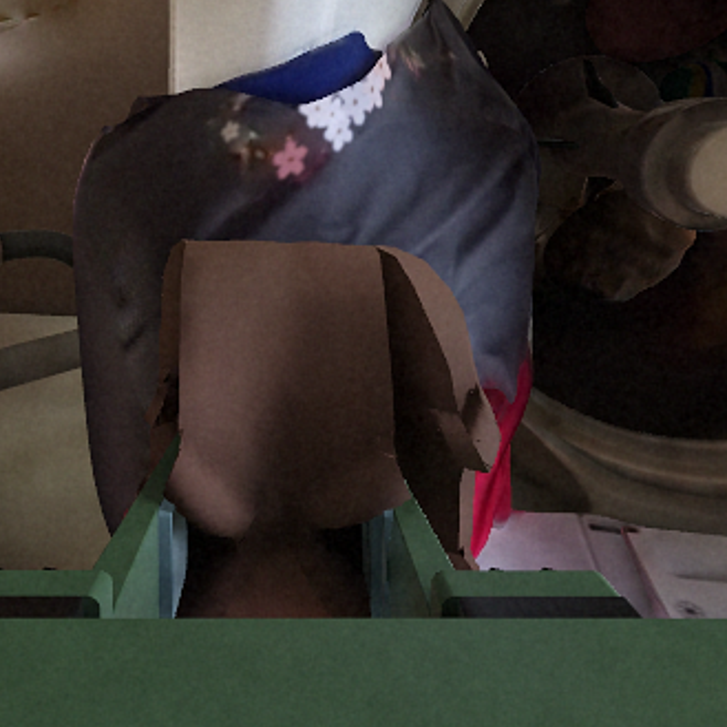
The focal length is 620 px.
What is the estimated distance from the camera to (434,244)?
238 millimetres

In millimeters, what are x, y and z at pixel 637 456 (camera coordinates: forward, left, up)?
(519, -201, -61)

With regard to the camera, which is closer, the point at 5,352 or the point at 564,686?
the point at 564,686

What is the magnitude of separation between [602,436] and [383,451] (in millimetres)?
424

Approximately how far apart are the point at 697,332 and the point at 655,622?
81.8 cm

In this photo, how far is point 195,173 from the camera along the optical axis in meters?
0.199

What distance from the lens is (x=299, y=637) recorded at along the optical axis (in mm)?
81

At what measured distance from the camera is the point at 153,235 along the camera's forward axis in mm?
201

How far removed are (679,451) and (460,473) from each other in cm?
42.5

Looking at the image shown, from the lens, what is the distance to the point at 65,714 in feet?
0.219

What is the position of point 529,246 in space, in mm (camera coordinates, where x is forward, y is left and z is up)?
(316, -81, 62)

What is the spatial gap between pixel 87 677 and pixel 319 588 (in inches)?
2.94

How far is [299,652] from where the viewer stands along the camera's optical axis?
0.257 ft

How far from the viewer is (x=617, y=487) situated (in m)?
0.491

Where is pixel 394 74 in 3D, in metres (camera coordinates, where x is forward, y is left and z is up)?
(0.249, -0.013, 0.125)

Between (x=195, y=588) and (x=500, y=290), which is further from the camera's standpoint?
(x=500, y=290)

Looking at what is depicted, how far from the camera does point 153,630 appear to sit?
0.080m

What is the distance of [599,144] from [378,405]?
582mm

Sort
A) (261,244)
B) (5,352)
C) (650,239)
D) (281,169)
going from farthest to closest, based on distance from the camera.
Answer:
(650,239), (5,352), (281,169), (261,244)

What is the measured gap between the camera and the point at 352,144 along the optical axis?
0.727 ft

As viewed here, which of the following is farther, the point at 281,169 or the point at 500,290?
the point at 500,290

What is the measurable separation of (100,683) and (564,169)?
81.3 centimetres

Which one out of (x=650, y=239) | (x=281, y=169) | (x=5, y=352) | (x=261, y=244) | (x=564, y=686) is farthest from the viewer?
(x=650, y=239)
